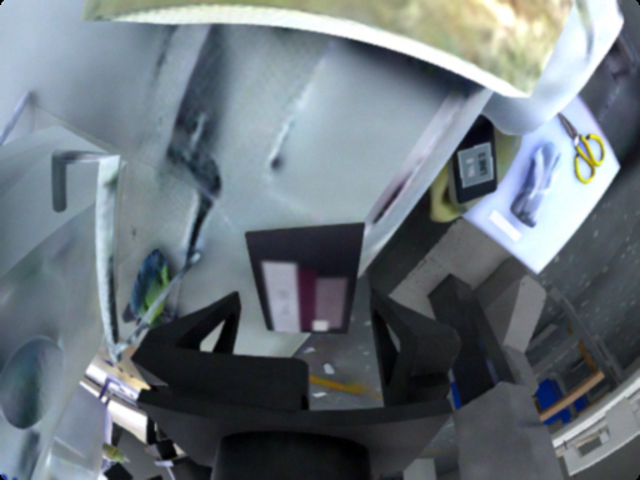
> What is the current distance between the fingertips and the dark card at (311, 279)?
1.4 centimetres
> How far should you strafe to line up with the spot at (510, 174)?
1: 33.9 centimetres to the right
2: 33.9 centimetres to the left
1
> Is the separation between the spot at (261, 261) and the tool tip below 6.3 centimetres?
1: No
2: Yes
2
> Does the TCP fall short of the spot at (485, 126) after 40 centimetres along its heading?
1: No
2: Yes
1
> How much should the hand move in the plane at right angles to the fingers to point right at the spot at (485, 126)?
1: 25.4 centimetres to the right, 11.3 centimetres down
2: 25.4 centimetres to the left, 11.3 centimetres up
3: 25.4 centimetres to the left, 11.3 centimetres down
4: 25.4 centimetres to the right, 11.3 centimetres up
4
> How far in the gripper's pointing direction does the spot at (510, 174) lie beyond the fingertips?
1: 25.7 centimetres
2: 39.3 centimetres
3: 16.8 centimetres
1
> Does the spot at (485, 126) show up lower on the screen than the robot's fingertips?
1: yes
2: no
2
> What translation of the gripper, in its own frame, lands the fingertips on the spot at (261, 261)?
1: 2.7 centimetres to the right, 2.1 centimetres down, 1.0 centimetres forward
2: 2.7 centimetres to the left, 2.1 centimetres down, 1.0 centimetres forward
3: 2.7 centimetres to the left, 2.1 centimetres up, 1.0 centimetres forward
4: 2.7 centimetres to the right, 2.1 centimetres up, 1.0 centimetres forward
3
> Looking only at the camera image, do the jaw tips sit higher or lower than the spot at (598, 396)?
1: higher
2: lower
1
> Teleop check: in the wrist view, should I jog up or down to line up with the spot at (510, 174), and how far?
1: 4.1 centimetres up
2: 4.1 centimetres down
1
